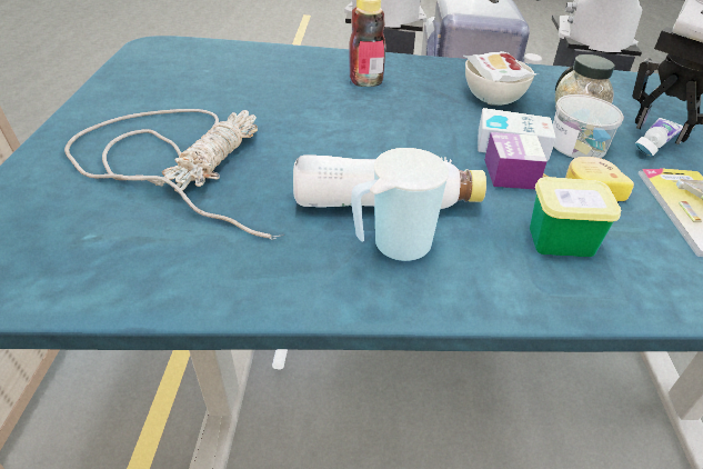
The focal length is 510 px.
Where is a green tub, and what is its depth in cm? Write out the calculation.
Pixel: (561, 237)
Edges: (531, 220), (599, 245)
Apparent size = √((599 - 531)² + (245 - 220)²) = 72 px
Actual size ≈ 8.3 cm
Distance = focal length · actual size / apparent size = 510 · 8.3 / 72 = 58.8 cm
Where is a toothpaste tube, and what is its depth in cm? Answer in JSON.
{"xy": [664, 128], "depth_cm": 80.5}
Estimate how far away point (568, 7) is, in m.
1.209
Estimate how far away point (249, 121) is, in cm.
69.2
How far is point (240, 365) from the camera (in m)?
1.246
